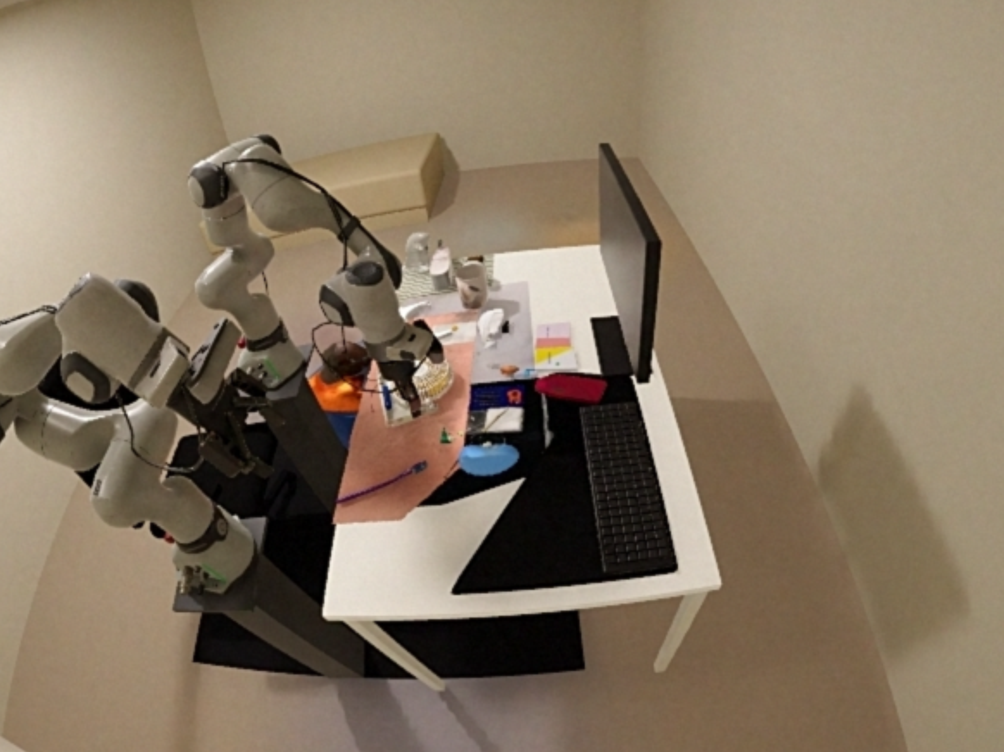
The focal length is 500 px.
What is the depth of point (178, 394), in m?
0.465
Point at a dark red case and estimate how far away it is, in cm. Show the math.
Location: (552, 385)
Endpoints: (536, 382), (603, 392)
Size in the image = sqrt((603 - 536)**2 + (392 - 382)**2) = 68 px
Real size ~ 16.3 cm
Depth = focal length * real size / size in the image = 500 * 16.3 / 68 = 119.9 cm
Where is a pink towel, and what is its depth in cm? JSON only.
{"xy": [389, 459], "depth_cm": 108.0}
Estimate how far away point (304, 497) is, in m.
1.885
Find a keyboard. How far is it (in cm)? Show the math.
Location: (639, 511)
Endpoints: (591, 492), (655, 482)
Size in the image = sqrt((655 - 591)**2 + (492 - 482)**2) = 65 px
Real size ~ 12.8 cm
Depth = focal length * real size / size in the image = 500 * 12.8 / 65 = 98.5 cm
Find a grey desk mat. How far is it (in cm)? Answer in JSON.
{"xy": [518, 306], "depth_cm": 144.7}
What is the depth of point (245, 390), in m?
0.601
